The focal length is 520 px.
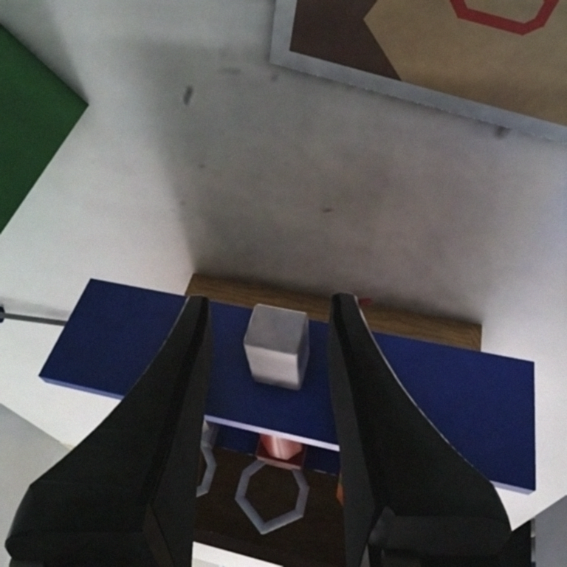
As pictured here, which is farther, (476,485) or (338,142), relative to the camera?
(338,142)

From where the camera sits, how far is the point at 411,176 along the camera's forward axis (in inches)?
8.23

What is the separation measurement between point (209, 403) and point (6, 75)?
0.472ft

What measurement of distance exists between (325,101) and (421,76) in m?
0.036

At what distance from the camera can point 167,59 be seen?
191 mm

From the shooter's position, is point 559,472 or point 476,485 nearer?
point 476,485

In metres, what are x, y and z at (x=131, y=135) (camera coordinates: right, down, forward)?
(-0.068, -0.066, 0.229)

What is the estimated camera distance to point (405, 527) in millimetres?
85

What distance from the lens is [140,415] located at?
0.106 meters

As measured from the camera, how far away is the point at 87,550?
0.086m

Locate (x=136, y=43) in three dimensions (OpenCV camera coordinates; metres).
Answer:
(-0.053, -0.087, 0.188)

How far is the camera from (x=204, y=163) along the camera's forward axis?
0.233 m

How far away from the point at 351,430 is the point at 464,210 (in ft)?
0.447

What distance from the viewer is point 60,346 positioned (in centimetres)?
17.6

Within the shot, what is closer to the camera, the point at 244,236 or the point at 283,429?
the point at 283,429

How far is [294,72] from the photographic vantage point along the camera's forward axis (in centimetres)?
18.2

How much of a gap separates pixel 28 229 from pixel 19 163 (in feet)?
0.476

